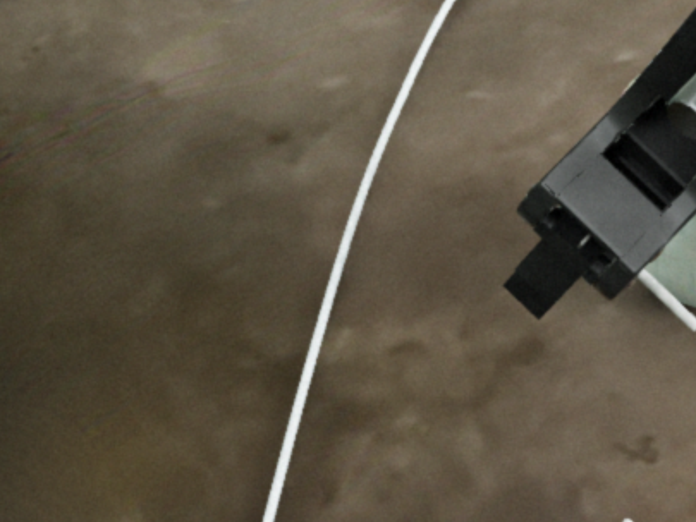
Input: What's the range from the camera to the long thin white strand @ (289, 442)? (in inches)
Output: ~18.8 inches.
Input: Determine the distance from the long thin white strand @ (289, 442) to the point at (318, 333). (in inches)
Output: ~1.3 inches.
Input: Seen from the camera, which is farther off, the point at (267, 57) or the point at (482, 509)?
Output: The point at (267, 57).
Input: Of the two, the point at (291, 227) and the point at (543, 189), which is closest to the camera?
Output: The point at (543, 189).
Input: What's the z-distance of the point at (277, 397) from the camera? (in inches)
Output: ~19.3 inches.
